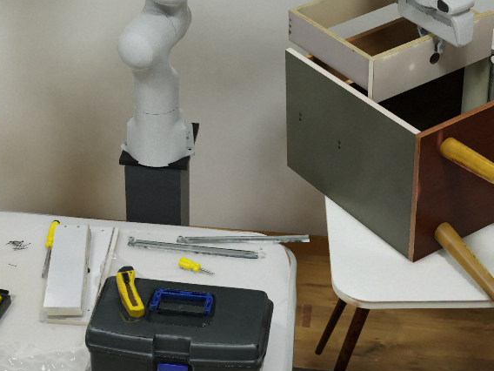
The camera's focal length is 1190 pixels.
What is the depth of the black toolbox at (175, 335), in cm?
237.3
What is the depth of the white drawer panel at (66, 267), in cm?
271.1
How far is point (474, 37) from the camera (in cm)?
263.4
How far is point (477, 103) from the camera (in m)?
2.803
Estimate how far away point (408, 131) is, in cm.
244.9
